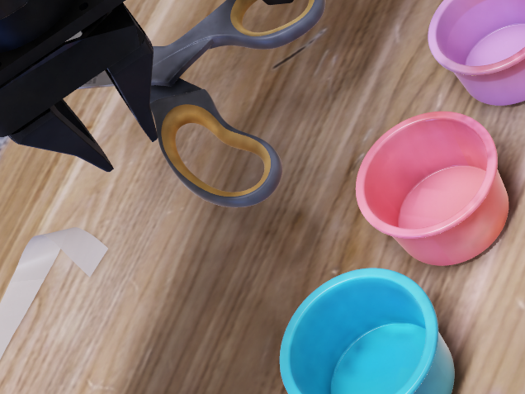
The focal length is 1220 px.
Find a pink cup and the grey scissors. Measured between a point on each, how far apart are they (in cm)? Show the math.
Pink cup: at (449, 201), depth ≈ 59.9 cm
Grey scissors: at (167, 97), depth ≈ 61.4 cm
Difference in the image plane ≈ 14.8 cm
Depth difference = 61.4 - 59.9 = 1.5 cm
Distance = √(difference in the image plane² + depth difference²) = √(14.8² + 1.5²) = 14.9 cm
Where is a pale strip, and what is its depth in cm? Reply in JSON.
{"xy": [87, 255], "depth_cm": 69.5}
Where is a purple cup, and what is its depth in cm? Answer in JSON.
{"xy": [511, 44], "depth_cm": 63.7}
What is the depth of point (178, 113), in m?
0.608
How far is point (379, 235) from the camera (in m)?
0.614
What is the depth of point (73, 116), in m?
0.546
